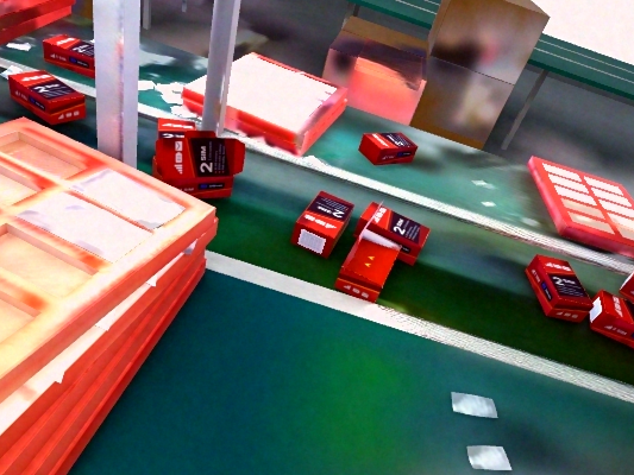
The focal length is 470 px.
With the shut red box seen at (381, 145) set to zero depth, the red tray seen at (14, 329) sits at -78.3 centimeters.
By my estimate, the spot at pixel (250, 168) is 111.2 centimeters from the camera.
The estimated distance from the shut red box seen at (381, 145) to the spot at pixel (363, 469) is 85.5 centimeters.
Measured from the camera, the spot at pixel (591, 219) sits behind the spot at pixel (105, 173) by 61.5 centimeters.
